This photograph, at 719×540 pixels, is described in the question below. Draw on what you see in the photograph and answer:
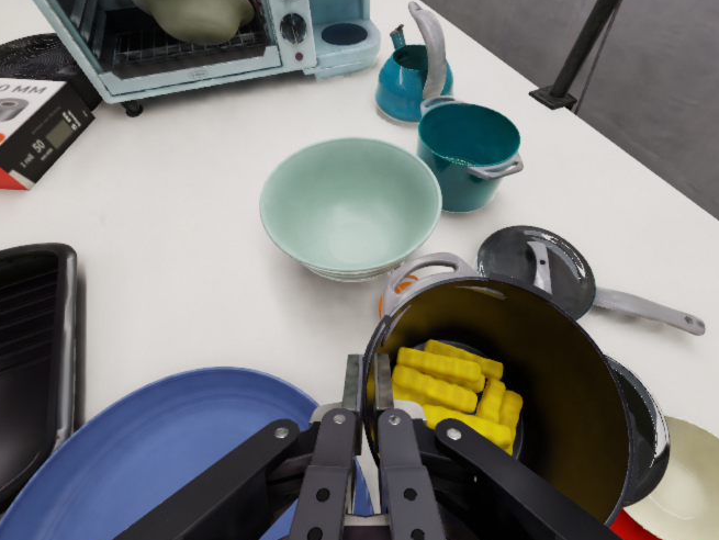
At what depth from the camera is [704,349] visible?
0.304 metres

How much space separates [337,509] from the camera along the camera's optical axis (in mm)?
82

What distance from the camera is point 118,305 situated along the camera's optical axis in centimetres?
34.8

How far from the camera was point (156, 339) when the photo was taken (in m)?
0.327

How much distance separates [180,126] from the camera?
1.647 ft

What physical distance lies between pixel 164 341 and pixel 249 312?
0.082 m

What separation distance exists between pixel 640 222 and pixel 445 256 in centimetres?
36.4

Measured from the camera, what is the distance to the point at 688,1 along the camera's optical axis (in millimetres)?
475

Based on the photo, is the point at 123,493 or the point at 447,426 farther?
the point at 123,493

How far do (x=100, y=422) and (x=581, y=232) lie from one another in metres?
0.502

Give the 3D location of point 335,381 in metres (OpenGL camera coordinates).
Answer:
(-0.021, -0.100, -0.301)

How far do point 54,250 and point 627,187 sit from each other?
2.213 ft

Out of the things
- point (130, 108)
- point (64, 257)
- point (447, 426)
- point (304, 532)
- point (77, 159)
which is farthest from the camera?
point (130, 108)

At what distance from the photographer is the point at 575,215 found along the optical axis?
15.42 inches

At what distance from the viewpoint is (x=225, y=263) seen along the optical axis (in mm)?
370

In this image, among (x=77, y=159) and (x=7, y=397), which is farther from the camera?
(x=77, y=159)

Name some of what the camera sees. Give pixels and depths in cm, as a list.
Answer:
- mint green bowl (343, 182): 37.4 cm
- teal kettle (406, 93): 45.3 cm
- teal pot (453, 128): 41.0 cm

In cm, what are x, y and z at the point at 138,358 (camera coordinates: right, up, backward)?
(-20.6, -8.2, -31.8)
